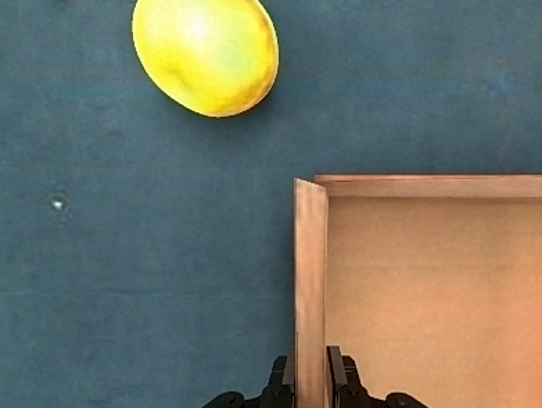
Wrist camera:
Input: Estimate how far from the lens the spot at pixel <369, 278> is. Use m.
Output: 0.227 m.
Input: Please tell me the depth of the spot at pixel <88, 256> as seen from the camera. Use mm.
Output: 258 mm.
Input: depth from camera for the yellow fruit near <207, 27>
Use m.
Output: 0.166 m.
